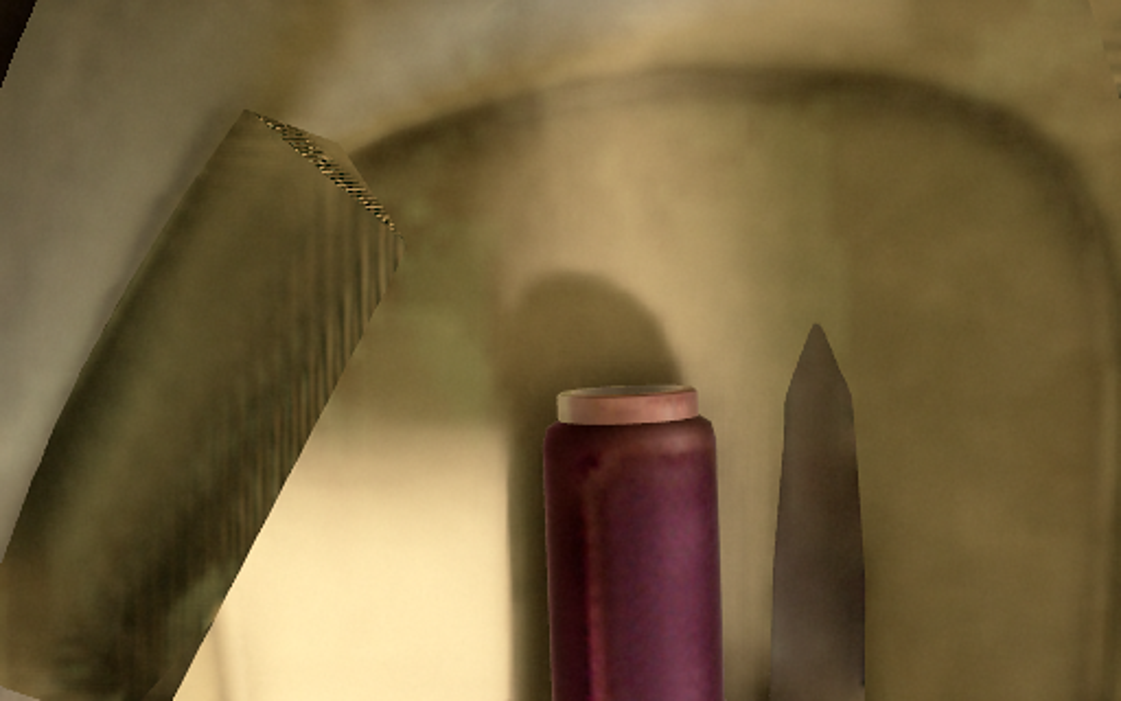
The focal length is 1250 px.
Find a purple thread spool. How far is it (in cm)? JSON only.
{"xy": [653, 531], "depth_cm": 13.5}
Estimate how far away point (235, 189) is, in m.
0.08
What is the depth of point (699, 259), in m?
0.15
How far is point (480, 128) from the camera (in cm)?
15.3
